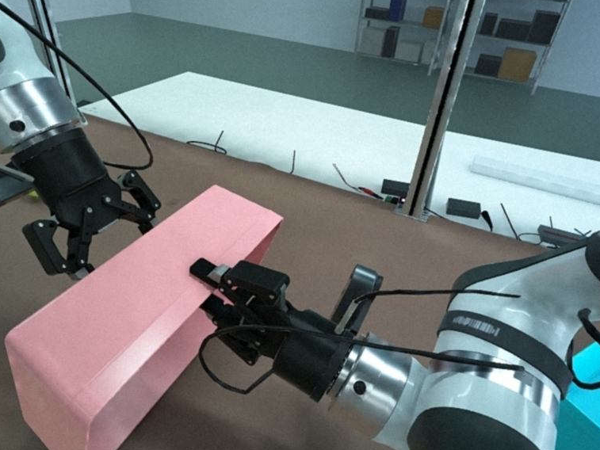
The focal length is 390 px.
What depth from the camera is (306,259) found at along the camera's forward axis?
0.80m

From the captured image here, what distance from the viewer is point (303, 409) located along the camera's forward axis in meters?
0.55

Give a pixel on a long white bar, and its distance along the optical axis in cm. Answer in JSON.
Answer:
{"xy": [521, 178], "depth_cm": 114.3}

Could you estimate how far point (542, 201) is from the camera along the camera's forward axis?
3.556 ft

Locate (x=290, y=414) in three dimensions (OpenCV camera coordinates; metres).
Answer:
(-0.013, 0.259, 0.539)

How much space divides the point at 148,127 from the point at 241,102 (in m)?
0.40

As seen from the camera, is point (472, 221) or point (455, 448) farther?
point (472, 221)

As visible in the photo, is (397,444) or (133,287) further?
(133,287)

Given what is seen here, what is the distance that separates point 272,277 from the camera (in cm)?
37.7

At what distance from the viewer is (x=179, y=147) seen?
3.843 ft

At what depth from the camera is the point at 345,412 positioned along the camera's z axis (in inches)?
14.24

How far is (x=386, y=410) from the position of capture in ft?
1.14

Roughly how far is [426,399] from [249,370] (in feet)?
1.14

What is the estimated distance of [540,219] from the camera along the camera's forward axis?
1.01m

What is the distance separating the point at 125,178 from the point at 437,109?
24.20 inches

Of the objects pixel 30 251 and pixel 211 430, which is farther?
pixel 30 251

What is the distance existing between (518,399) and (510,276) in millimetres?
100

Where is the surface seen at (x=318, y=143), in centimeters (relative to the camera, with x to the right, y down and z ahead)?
(5.9, -26.5, 128.6)
